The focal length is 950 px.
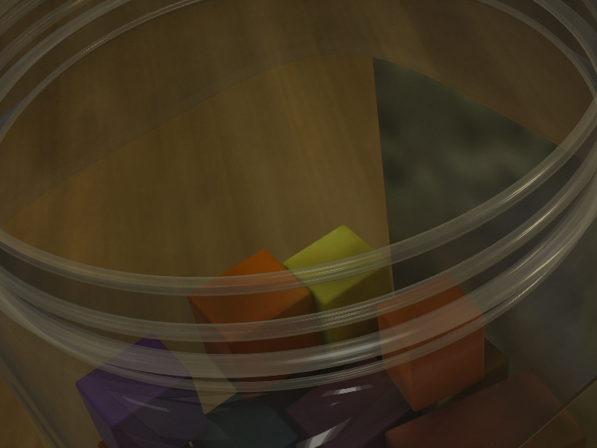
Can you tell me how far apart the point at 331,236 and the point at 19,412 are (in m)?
0.15

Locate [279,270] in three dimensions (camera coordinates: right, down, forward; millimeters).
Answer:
(-5, 13, 266)

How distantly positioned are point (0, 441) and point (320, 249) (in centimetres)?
15.0

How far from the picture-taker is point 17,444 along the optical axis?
339mm

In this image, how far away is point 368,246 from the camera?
27.0 cm

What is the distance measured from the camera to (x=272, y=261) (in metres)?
0.27

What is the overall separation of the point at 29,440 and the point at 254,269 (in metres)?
0.13

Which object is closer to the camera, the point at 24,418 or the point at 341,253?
the point at 341,253

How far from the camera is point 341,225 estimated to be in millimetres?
277

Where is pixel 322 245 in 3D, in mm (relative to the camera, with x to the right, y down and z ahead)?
(7, 6, 273)

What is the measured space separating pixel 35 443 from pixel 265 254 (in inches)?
5.03

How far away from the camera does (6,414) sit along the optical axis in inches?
13.76

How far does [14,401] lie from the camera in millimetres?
353

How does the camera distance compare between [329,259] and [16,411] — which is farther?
[16,411]

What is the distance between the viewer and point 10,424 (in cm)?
34.6

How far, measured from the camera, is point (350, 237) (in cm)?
27.3

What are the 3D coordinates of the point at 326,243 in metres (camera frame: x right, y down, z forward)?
(0.008, 0.005, 0.273)

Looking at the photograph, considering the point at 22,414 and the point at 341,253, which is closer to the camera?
the point at 341,253

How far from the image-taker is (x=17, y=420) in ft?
1.14
